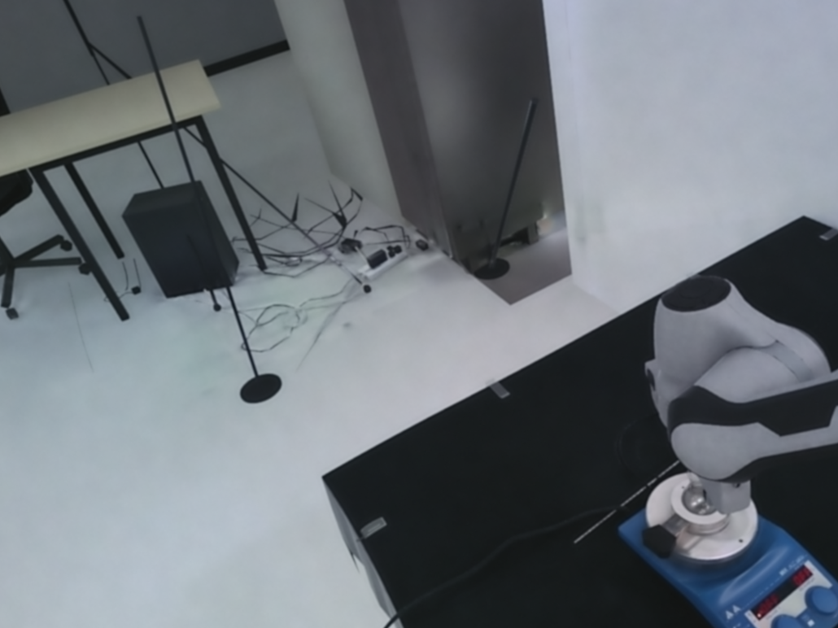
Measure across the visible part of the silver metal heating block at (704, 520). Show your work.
Physical size ≈ 14.3 cm
Edge pixels: (646, 511), (757, 529)
Size in the image = sqrt((757 - 646)^2 + (529 - 511)^2) = 112 px
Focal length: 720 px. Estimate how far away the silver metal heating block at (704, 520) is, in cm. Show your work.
Distance from the camera = focal length * physical size / size in the image = 720 * 14.3 / 112 = 91.9 cm
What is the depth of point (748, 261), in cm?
154.3
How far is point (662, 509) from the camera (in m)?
0.983
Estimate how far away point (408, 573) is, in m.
1.085
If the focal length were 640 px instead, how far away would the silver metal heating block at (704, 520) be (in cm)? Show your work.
Distance from the camera = focal length * physical size / size in the image = 640 * 14.3 / 112 = 81.7 cm
